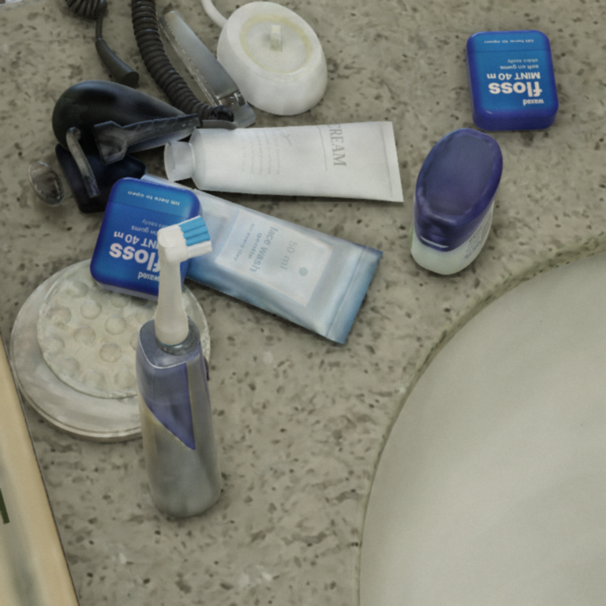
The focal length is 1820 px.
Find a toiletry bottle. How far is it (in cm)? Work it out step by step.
Pixel: (475, 160)
Edge pixels: (438, 273), (469, 128)
Apparent span = sqrt((469 - 438)^2 + (273 - 128)^2) = 148 px
True span: about 6.9 cm
Depth = focal length * true span / apparent span = 1820 * 6.9 / 148 = 84.9 cm
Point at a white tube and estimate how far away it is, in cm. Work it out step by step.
Pixel: (242, 159)
Edge pixels: (193, 161), (397, 161)
Apparent span = 397 - 193 = 204 px
True span: about 10.1 cm
Depth = focal length * true span / apparent span = 1820 * 10.1 / 204 = 90.1 cm
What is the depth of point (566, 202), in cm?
88.4
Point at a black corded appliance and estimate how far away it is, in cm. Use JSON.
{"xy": [94, 122], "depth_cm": 85.7}
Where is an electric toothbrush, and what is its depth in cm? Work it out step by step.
Pixel: (173, 383)
Edge pixels: (140, 421), (212, 413)
Apparent span = sqrt((212 - 140)^2 + (421 - 413)^2) = 72 px
True span: about 2.9 cm
Depth = focal length * true span / apparent span = 1820 * 2.9 / 72 = 73.3 cm
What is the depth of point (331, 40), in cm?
92.7
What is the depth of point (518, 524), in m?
0.940
